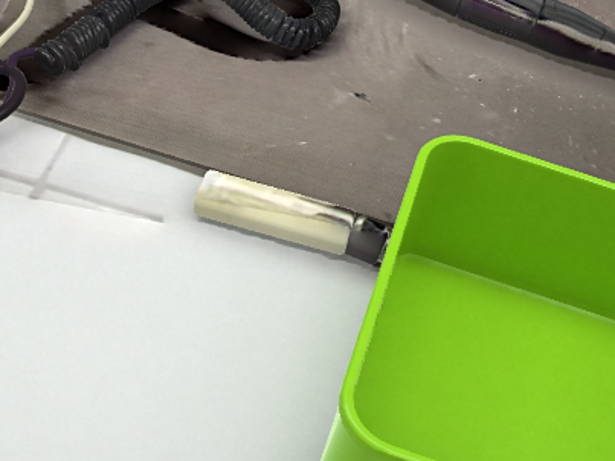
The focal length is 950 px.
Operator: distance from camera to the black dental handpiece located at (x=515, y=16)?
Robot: I'd say 48.6 centimeters.
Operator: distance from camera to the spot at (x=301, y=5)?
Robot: I'd say 49.5 centimeters.
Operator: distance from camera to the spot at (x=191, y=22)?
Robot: I'd say 47.1 centimeters.
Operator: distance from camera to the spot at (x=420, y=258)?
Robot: I'd say 38.8 centimeters.
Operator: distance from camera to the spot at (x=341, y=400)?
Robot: I'd say 26.3 centimeters.
